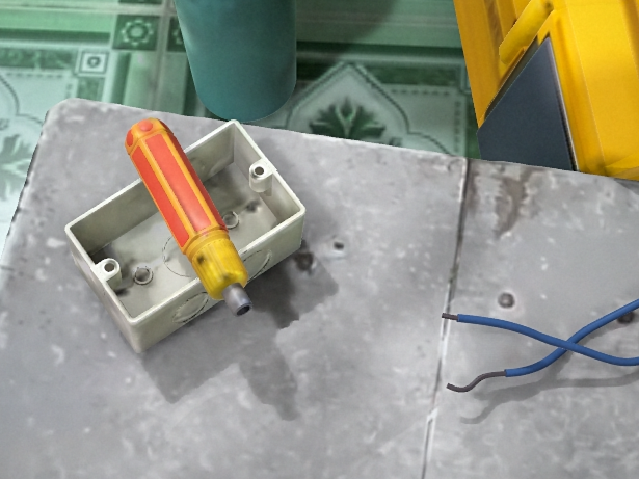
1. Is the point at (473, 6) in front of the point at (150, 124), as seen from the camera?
No.
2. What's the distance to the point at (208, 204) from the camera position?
The scene depth at the point at (208, 204) is 62.1 cm.
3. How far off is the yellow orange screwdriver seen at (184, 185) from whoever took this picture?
The yellow orange screwdriver seen at (184, 185) is at a depth of 62.2 cm.
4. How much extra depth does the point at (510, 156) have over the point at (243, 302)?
The distance from the camera to the point at (510, 156) exceeds that to the point at (243, 302) by 18.7 cm.
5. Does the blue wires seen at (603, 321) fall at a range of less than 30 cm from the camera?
No.
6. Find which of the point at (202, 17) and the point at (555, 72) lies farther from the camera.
Seen from the camera, of the point at (202, 17) and the point at (555, 72) the further one is the point at (202, 17).
